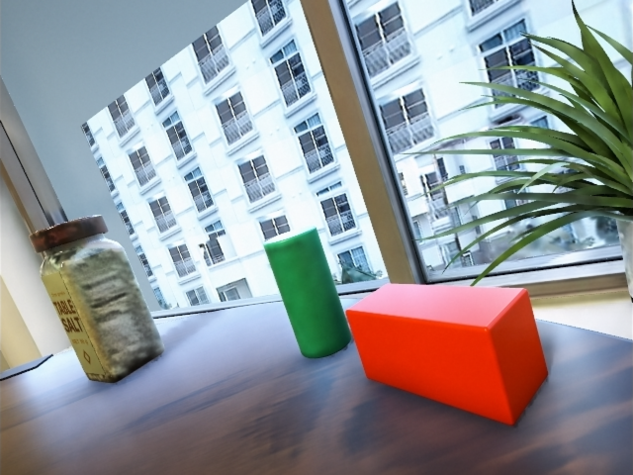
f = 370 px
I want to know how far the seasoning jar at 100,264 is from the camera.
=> 24.6 centimeters
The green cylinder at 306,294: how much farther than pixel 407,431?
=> 6.0 centimeters
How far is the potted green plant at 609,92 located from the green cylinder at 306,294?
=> 40.2 centimeters
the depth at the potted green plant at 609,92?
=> 37.7 centimeters
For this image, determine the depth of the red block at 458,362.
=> 11.3 centimeters
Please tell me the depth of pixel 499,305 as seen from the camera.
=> 11.2 centimeters
